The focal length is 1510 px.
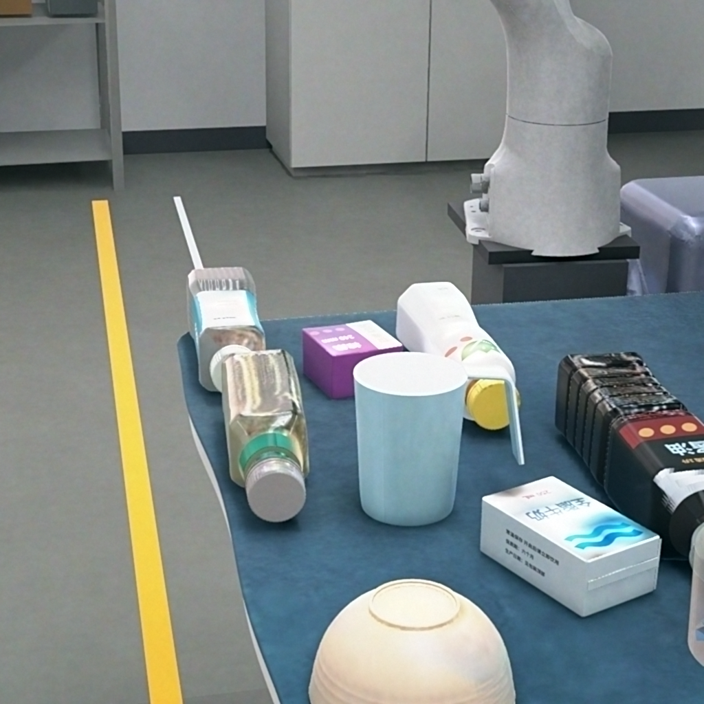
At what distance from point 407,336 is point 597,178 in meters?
0.403

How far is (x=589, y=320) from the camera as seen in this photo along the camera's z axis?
1.458 metres

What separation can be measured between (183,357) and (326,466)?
26.3 cm

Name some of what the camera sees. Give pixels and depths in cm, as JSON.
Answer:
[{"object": "clear bottle", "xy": [265, 408], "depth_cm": 109.8}, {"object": "light blue mug", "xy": [416, 441], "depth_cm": 102.2}]

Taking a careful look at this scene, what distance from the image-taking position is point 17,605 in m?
2.345

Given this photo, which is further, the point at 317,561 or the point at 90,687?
the point at 90,687

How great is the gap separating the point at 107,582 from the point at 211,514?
11.11 inches

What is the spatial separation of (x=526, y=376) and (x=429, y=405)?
322mm

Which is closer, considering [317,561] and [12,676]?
[317,561]

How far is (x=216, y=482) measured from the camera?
1154mm

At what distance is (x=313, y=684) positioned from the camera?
2.776ft

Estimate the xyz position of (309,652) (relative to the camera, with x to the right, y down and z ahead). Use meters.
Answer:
(-0.025, 0.179, 0.898)

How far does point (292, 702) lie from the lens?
0.848 meters

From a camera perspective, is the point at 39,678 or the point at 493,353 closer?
the point at 493,353

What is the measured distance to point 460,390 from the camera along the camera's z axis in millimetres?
1027

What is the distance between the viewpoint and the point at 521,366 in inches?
52.74

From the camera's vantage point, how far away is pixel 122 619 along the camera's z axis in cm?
231.0

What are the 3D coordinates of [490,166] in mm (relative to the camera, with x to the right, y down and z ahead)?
(156, -208, 1692)
